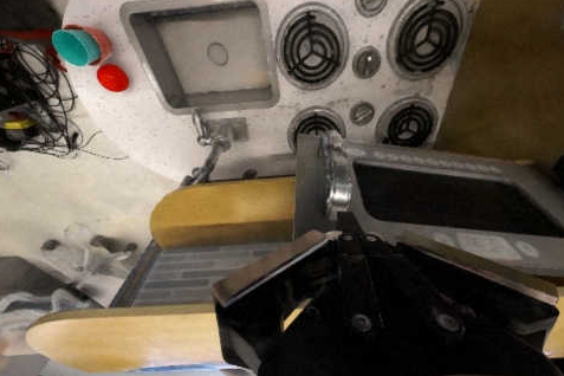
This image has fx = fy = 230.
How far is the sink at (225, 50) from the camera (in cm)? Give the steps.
True span ≈ 25.4 cm
Endpoints: (139, 60), (273, 46)
Span in the image = √((273 − 139)² + (60 − 46)²) = 135 px
Distance from the camera = focal length × true span ÷ span in the image = 230 × 25.4 ÷ 135 = 43.3 cm
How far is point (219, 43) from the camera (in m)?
0.472
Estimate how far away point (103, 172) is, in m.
1.275
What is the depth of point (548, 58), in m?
0.278
